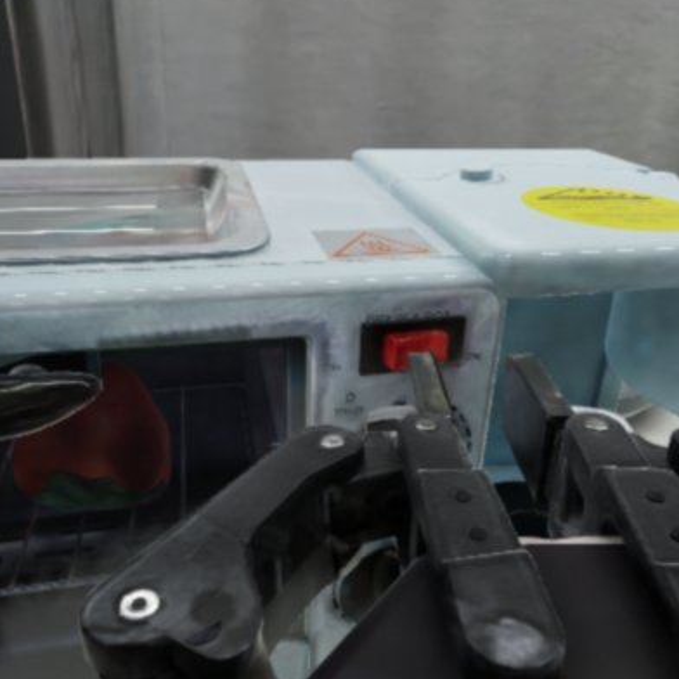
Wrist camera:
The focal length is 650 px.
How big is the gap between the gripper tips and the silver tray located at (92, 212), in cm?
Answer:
17.4cm
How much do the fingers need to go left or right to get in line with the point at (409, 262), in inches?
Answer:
0.5in left
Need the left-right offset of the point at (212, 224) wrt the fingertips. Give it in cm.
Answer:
8.4cm left
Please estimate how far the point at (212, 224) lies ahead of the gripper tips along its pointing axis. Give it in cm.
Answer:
9.5cm
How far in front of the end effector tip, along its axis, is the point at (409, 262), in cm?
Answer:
3.0cm
